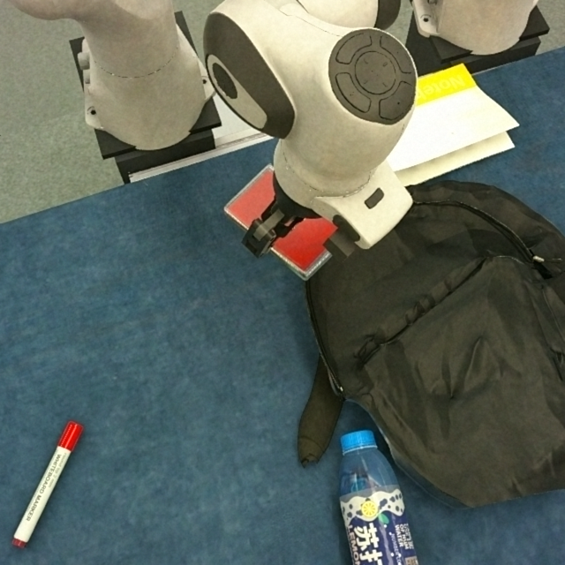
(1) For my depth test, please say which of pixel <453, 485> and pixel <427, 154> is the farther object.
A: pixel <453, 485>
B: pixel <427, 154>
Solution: B
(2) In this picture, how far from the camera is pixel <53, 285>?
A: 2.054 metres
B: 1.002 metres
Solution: B
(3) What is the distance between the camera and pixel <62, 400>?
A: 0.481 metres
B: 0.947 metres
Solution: B
